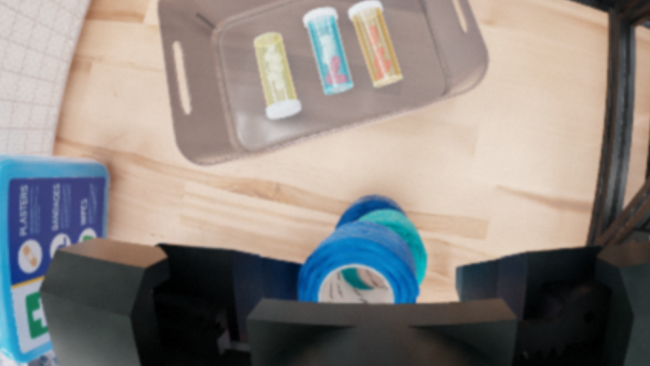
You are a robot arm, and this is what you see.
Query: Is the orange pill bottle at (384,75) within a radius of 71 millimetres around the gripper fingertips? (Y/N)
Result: N
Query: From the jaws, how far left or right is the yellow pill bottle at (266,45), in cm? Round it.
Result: For the yellow pill bottle at (266,45): 9 centimetres to the left.
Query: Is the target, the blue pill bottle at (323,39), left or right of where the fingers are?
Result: Confirmed: left.
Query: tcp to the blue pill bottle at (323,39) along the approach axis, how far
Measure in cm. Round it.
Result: About 10 centimetres along the axis.
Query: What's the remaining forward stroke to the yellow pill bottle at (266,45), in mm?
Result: Approx. 105 millimetres.
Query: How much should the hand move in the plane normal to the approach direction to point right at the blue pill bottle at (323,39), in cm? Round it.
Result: The in-plane displacement from the gripper axis to the blue pill bottle at (323,39) amounts to 4 centimetres to the left and 14 centimetres up.
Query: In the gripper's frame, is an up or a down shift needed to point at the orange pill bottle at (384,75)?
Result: For pointing at the orange pill bottle at (384,75), the required vertical shift in the gripper's own frame is up.
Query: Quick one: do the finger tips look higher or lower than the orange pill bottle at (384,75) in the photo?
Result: The finger tips are lower in the photo.
